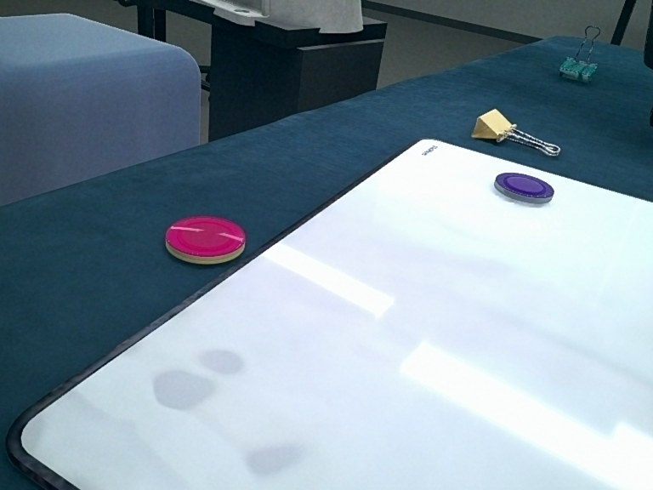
### Which is farther from the spot the photo was taken from, the point at (x=423, y=444) or the pink magnet at (x=184, y=237)?
the pink magnet at (x=184, y=237)

### Estimate the distance between the camera and the teal binder clip at (x=575, y=67). Roughly is fine.
61 centimetres

### Quick one: depth of the purple magnet at (x=507, y=184)? Roughly is fine.
30 centimetres

### I'm checking: the yellow binder clip at (x=485, y=125) further than 18 centimetres from the camera? Write 1 for yes and 0 for no.
1

